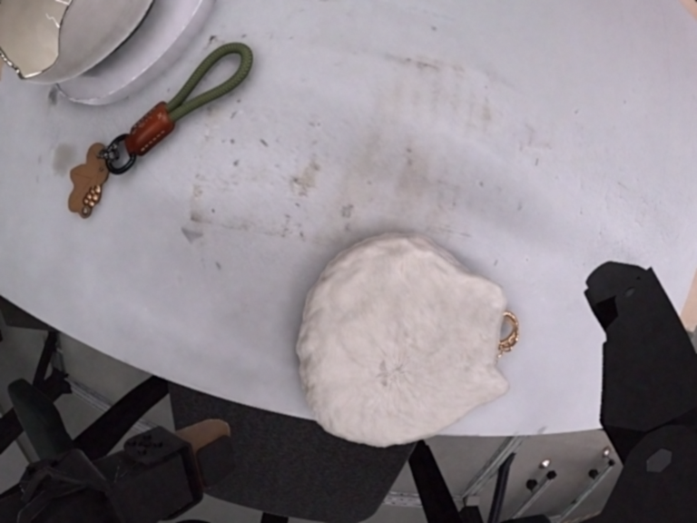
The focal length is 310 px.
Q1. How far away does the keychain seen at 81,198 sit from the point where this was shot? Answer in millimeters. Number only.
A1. 172

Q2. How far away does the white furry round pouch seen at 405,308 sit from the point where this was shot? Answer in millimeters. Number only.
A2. 160

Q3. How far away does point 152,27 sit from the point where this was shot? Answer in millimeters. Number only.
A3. 134

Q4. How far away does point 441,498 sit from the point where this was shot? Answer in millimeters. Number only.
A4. 392

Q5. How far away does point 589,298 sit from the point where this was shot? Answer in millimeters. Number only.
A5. 77

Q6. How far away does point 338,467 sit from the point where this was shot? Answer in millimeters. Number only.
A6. 497

